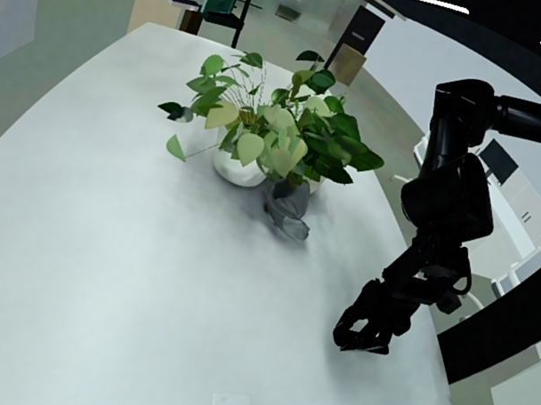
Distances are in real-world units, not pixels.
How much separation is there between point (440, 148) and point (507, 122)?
24.3cm

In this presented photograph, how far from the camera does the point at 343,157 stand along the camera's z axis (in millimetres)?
537

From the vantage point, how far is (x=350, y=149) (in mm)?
534

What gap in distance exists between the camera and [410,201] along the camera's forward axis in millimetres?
378

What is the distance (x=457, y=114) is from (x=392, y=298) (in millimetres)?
342

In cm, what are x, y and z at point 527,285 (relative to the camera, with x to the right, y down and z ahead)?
(64.1, 19.3, 49.9)

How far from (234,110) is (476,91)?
44.5 centimetres

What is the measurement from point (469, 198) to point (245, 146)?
33.8cm

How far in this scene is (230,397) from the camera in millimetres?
361

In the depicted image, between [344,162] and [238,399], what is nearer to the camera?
[238,399]

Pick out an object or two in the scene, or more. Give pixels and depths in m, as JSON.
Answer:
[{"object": "green plant", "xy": [257, 140], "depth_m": 0.463}]

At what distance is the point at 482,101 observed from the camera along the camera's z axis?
41.1cm

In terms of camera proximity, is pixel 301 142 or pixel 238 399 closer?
pixel 238 399

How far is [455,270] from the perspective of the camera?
314 millimetres

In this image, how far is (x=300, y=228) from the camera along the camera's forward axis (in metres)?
0.581

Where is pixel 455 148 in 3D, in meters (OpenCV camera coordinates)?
(0.286, -0.084, 0.381)

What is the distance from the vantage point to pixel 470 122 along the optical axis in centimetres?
42.7

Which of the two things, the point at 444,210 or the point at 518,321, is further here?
the point at 518,321
